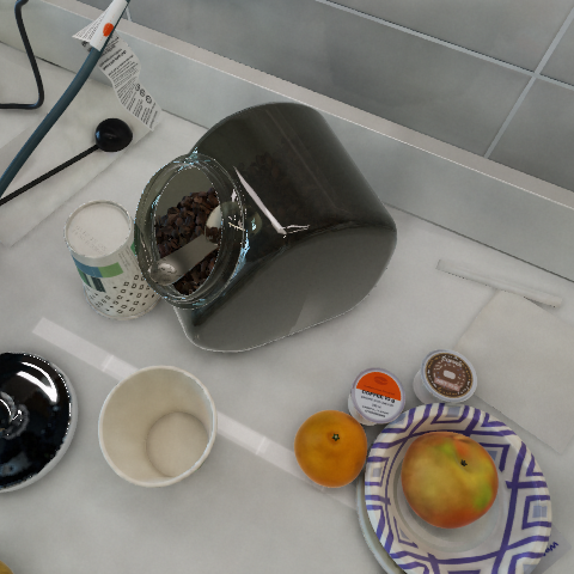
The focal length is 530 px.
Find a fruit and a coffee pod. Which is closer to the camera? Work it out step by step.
Fruit: at (449, 465), depth ≈ 42.3 cm
Coffee pod: at (456, 373), depth ≈ 47.2 cm
Depths: 42.3 < 47.2
Closer to the camera: fruit
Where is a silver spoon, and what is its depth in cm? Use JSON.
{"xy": [171, 263], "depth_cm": 44.6}
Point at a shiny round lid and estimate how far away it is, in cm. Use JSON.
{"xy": [32, 398], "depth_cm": 49.7}
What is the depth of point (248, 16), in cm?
49.7
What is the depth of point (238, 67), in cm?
55.3
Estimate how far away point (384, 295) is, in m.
0.555
